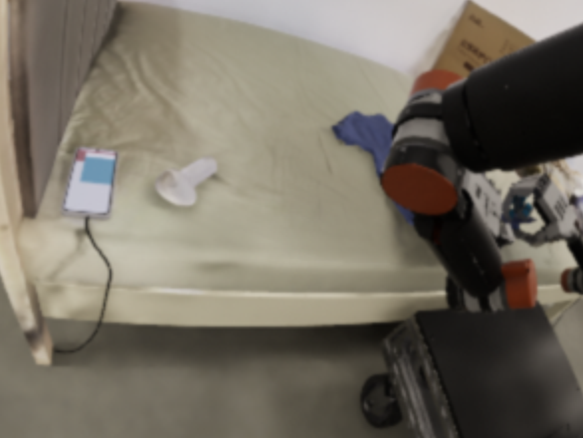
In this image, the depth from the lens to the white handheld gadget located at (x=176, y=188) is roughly 21.4 inches.
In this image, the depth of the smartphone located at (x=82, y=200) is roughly 19.1 inches.
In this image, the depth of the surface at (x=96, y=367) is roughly 28.6 inches.
